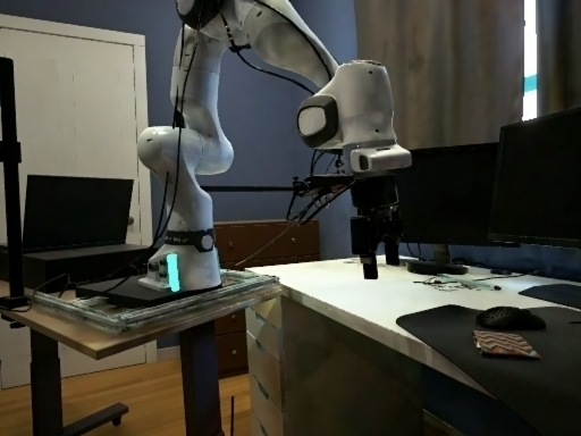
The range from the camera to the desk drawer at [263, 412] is 141.5 centimeters.
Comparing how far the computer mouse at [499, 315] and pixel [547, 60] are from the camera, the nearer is the computer mouse at [499, 315].
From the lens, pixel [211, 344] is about 98.4 centimeters away.
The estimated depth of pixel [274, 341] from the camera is 126.7 centimeters.
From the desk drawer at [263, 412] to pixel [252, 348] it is 23.2 centimeters.
